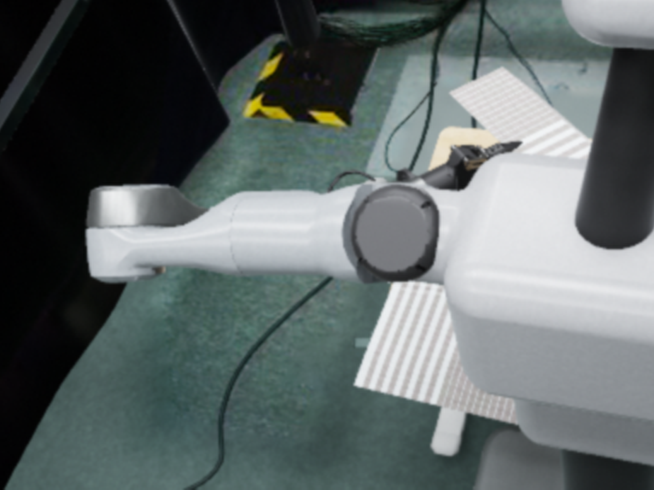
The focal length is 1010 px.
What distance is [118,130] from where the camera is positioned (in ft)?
8.98

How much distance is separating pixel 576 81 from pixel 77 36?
139.7cm

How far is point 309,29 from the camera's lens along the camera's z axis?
3.18 meters

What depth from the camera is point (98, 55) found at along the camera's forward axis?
102.56 inches

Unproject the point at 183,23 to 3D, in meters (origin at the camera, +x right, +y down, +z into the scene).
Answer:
(-0.423, -0.655, 2.978)

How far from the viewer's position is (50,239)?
251.4 cm

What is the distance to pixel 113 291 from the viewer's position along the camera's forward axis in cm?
277.3

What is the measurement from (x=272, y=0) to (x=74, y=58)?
84.8 cm

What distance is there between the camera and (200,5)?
3030 millimetres

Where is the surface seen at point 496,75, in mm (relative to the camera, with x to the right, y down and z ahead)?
(271, -271, 1609)

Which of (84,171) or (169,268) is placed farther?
(169,268)

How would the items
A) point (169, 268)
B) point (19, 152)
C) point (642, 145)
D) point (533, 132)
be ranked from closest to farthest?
point (642, 145) < point (533, 132) < point (19, 152) < point (169, 268)

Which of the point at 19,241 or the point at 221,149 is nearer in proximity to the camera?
the point at 19,241

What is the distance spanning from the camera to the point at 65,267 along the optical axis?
2.58 metres

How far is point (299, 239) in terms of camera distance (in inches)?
42.21

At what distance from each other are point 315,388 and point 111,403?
1.766ft

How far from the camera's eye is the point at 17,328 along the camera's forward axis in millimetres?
2500

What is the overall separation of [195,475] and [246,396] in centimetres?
23.1

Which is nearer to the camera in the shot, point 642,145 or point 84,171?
point 642,145

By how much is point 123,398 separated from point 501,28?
1583 mm

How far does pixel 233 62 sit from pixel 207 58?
0.14 m

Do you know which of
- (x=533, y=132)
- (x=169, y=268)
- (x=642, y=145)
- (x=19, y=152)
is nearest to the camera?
(x=642, y=145)

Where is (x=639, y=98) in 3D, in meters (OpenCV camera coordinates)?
(0.250, -0.118, 0.804)
